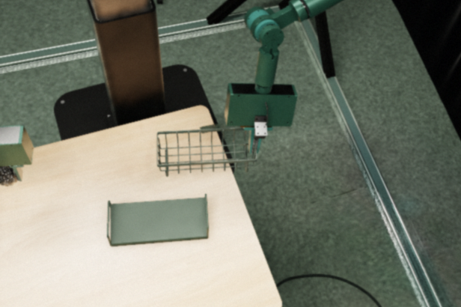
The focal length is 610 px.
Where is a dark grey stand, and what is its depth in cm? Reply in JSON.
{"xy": [182, 220], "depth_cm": 146.7}
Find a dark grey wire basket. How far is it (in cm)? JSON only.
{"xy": [228, 160], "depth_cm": 139.9}
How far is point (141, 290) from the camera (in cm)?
138.7
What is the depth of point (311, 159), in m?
2.35
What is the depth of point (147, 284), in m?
1.40
